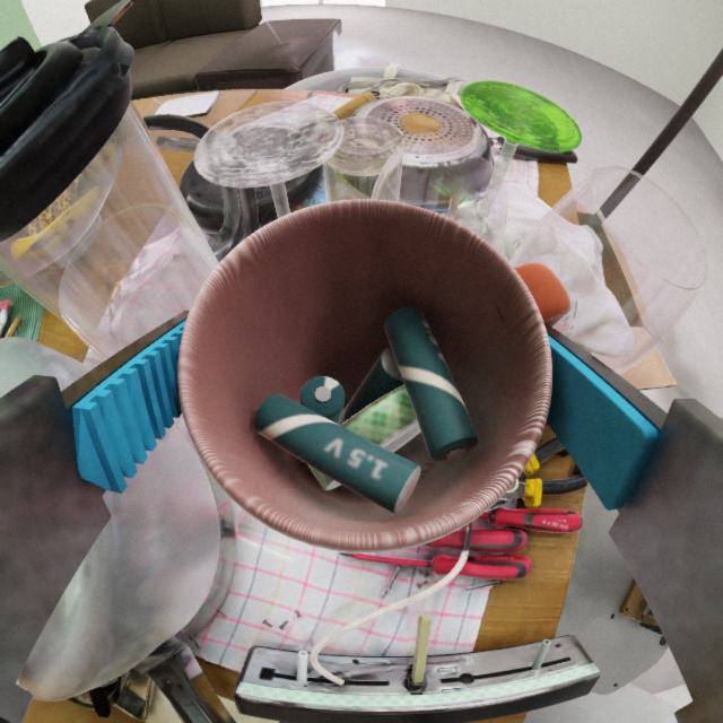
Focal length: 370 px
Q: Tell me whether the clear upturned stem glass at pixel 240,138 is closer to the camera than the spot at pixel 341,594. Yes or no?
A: yes
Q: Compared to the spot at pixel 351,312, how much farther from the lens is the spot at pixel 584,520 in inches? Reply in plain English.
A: Around 17.4 inches, I think.
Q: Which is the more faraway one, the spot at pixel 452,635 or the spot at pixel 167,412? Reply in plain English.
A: The spot at pixel 452,635, by depth.
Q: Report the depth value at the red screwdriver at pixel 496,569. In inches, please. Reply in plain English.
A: Estimated at 9.3 inches.
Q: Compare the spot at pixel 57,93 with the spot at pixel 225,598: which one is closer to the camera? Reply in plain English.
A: Going with the spot at pixel 57,93.
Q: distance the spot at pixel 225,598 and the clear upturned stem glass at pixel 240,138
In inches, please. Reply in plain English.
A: Around 12.5 inches.
